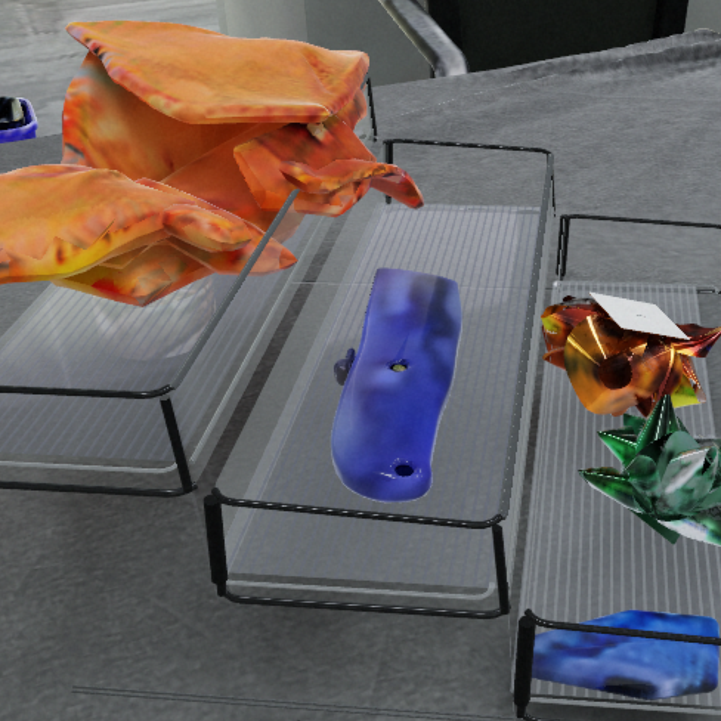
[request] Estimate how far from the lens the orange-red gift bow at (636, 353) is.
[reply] About 39 centimetres.
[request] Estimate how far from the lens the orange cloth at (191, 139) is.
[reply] About 43 centimetres.
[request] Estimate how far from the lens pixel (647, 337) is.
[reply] About 39 centimetres.
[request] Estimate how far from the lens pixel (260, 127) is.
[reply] About 45 centimetres.
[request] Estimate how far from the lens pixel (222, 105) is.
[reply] About 37 centimetres.
